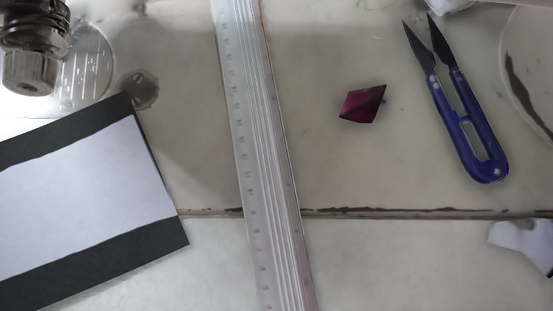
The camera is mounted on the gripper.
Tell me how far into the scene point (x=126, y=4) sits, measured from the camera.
Somewhere near 36.7 cm.

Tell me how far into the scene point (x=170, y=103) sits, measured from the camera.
Somewhere near 35.0 cm.

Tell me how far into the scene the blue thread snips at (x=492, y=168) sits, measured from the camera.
Somewhere near 33.7 cm.

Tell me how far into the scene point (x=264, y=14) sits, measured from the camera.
Somewhere near 36.9 cm.

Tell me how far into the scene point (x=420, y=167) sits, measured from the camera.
Somewhere near 34.4 cm.

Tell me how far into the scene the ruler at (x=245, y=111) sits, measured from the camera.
Somewhere near 34.7 cm.

